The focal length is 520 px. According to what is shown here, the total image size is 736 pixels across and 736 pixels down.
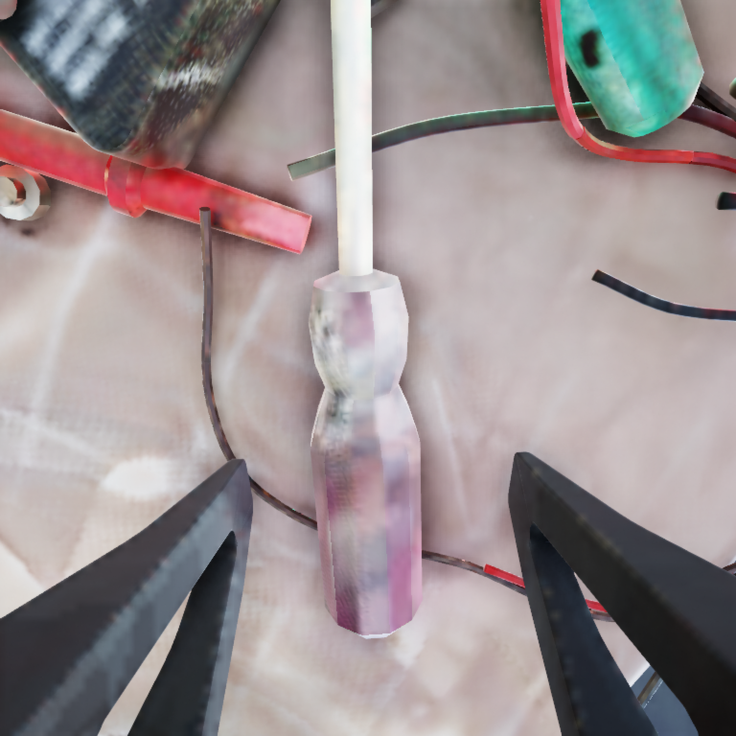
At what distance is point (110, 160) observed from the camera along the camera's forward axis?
0.325 ft

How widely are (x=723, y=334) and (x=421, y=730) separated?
133 millimetres

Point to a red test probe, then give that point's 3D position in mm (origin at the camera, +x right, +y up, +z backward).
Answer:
(230, 217), at (-28, 30, -104)

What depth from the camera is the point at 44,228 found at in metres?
0.112

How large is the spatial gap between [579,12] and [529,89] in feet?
0.062

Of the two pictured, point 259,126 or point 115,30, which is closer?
point 115,30

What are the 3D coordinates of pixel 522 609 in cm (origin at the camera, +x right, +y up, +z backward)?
(4.1, -6.4, -13.8)

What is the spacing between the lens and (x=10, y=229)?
112mm

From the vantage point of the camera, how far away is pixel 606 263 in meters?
0.116

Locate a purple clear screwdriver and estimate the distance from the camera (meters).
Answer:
(373, 494), 0.100 meters

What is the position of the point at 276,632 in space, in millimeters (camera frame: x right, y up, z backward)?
(-25, -71, -139)

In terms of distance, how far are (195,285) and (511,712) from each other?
14.4cm

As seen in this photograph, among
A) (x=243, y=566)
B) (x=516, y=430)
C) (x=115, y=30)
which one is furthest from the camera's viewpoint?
(x=516, y=430)

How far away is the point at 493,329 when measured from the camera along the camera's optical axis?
0.391 ft

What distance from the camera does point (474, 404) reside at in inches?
4.87

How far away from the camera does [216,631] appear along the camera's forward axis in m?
0.090

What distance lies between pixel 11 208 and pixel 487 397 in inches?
4.34

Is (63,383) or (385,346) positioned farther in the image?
(63,383)

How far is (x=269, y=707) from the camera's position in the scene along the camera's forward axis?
14.6 centimetres
